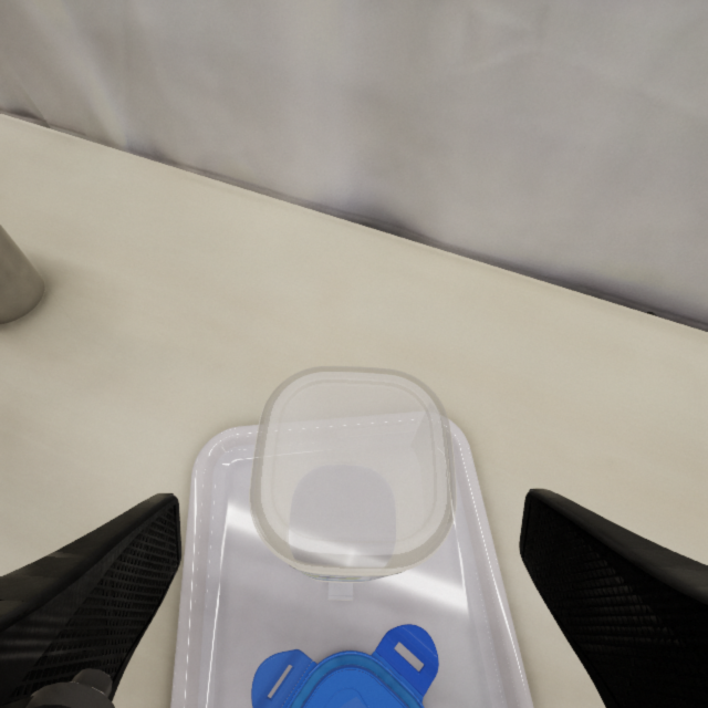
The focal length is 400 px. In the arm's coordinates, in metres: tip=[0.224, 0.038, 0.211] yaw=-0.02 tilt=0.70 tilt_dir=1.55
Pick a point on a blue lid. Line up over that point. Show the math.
Blue lid: pixel (356, 679)
Going straight down, the gripper lands at: (342, 548)
Error right in the picture ≈ 0.008 m
Error up in the picture ≈ -0.066 m
Picture right, in the arm's axes = (cos(yaw), sin(yaw)) = (cos(-0.02), sin(-0.02)) = (1.000, -0.020)
Picture up, in the arm's axes = (-sin(yaw), cos(yaw)) = (0.020, 1.000)
Move = error right * picture right + error up * picture up = 0.008 * (1.000, -0.020) + (-0.066) * (0.020, 1.000) = (0.007, -0.066) m
New position = tip + move = (0.224, 0.038) + (0.007, -0.066) = (0.231, -0.028) m
Length of the move = sqrt(0.007^2 + (-0.066)^2) = 0.066 m
Lined up to begin with (within 0.02 m)? 0.066 >= 0.02, so no
